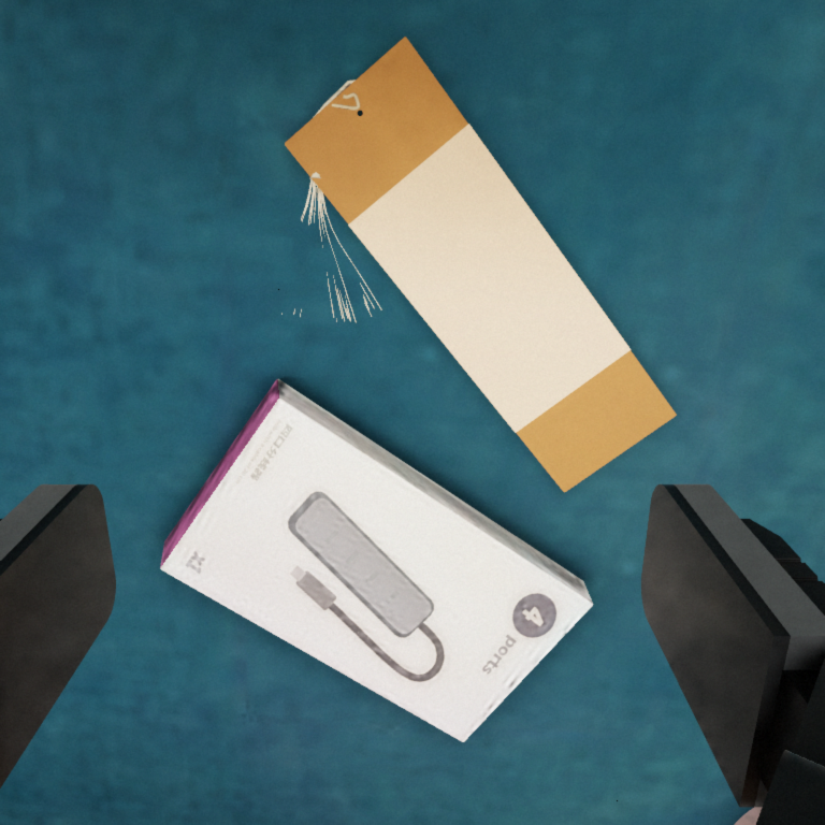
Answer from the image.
Operator: Side offset from my fingertips to the surface at (175, 812), in inches?
Robot: left: 5.5
Operator: Say the move that gets the fingers lined up with the cardboard tag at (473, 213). Report lengths in inches.
Robot: right: 1.3 and up: 1.0
Operator: How should I move — left/right, up/down — so the gripper aims at the surface at (110, 763), in inches?
Robot: left: 6.8 and down: 11.3
Operator: Quick one: depth of the cardboard tag, in inches? Number only.
Robot: 13.0
Operator: How far do the arm's fingertips sit from the surface at (241, 104), in inches? Number only.
Robot: 10.2
